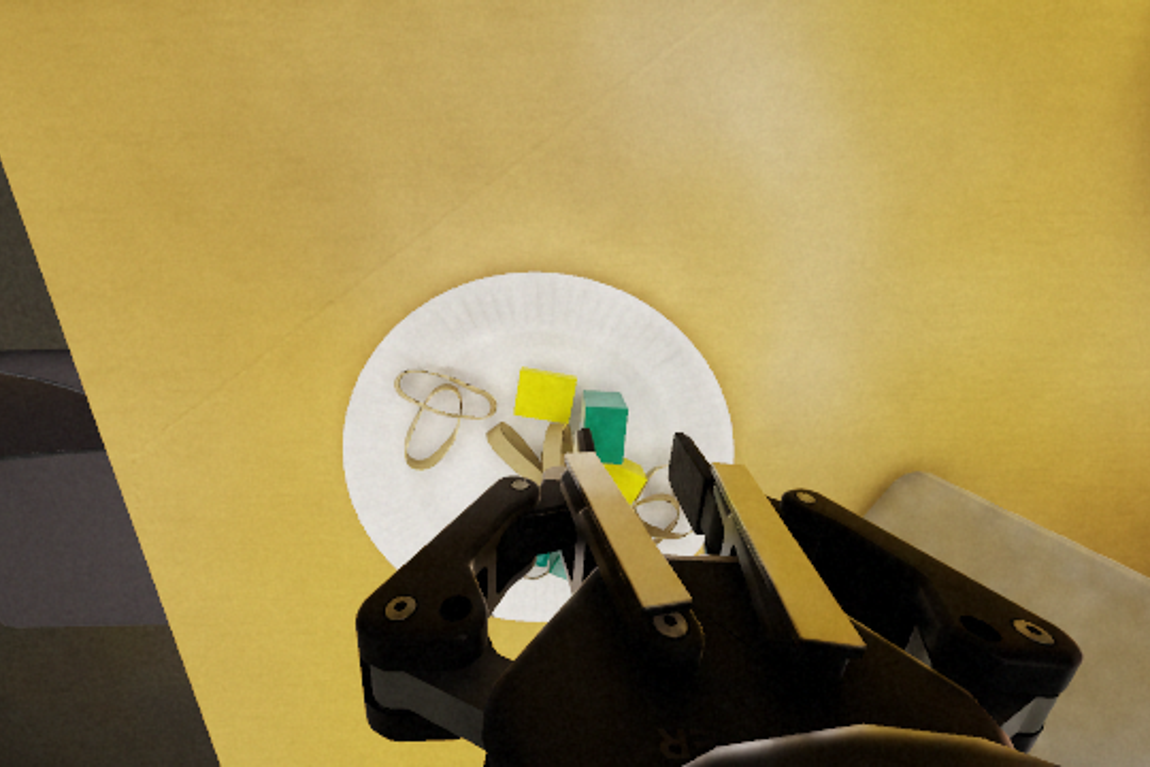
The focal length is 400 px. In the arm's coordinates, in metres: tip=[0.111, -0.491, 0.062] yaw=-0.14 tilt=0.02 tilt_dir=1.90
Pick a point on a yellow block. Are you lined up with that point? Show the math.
Yellow block: pixel (552, 393)
Where the gripper would land: (616, 416)
Offset right in the image ≈ -0.035 m
Offset up in the image ≈ 0.004 m
Image right, in the arm's axes = (cos(yaw), sin(yaw)) = (cos(-0.14), sin(-0.14)) = (0.990, -0.140)
Image up, in the arm's axes = (-sin(yaw), cos(yaw)) = (0.140, 0.990)
Move = offset right × image right + offset up × image up = -0.035 × (0.990, -0.140) + 0.004 × (0.140, 0.990) = (-0.034, 0.009) m
Goal = tip + move = (0.111, -0.491) + (-0.034, 0.009) = (0.077, -0.482) m
Distance to move = √((-0.034)² + 0.009²) = 0.035 m
Lined up (within 0.02 m)? 0.035 ≥ 0.02, so no
